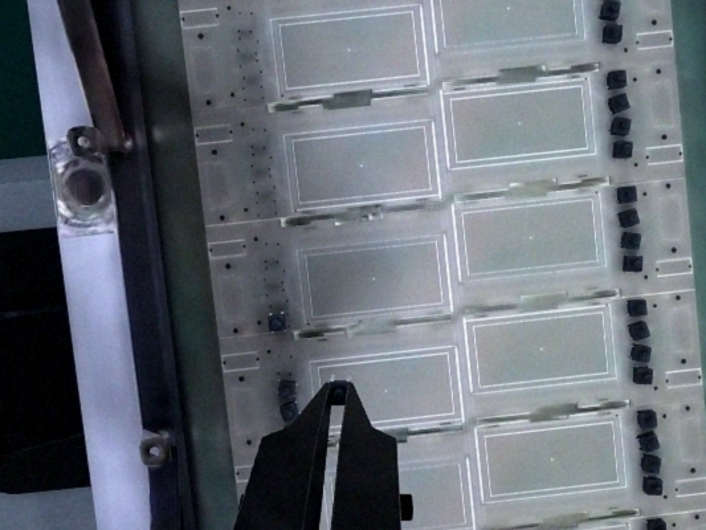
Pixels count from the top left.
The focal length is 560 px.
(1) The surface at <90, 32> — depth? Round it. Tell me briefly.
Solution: 19 cm.
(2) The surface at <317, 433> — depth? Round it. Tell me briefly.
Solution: 12 cm.
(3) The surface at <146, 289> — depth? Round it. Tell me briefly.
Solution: 21 cm.
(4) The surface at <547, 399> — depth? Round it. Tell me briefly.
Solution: 22 cm.
